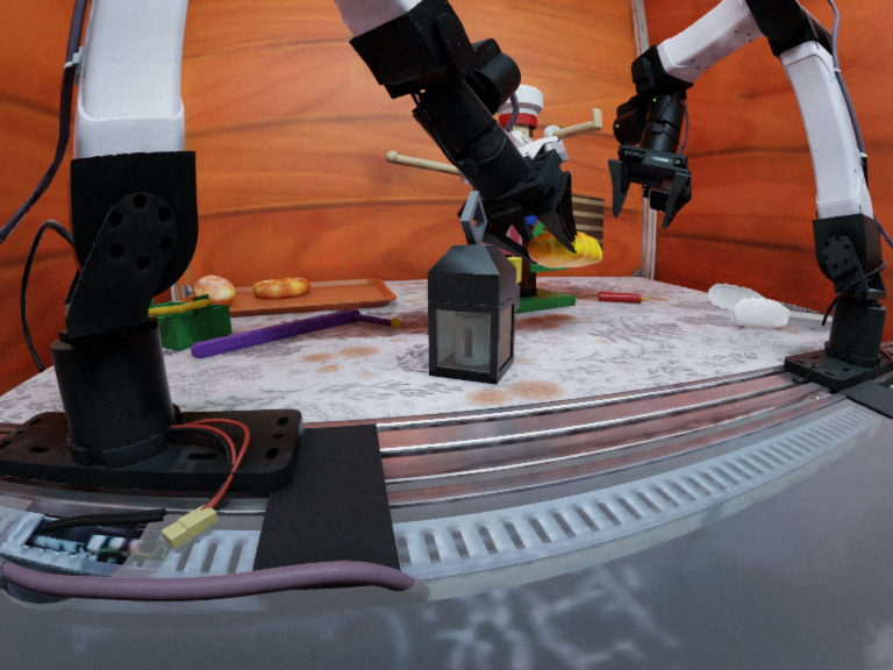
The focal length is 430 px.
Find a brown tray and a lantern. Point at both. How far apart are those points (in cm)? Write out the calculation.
Brown tray: pixel (333, 297), depth ≈ 70.9 cm
Lantern: pixel (480, 332), depth ≈ 31.5 cm
Difference in the image plane ≈ 22.8 cm
Depth difference = 70.9 - 31.5 = 39.4 cm
Distance = √(difference in the image plane² + depth difference²) = √(22.8² + 39.4²) = 45.5 cm
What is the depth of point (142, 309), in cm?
15.2
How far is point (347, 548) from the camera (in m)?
0.138
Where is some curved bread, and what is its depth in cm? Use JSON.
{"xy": [262, 290], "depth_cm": 68.9}
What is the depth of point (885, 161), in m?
0.387
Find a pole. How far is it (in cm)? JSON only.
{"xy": [236, 344], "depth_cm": 40.7}
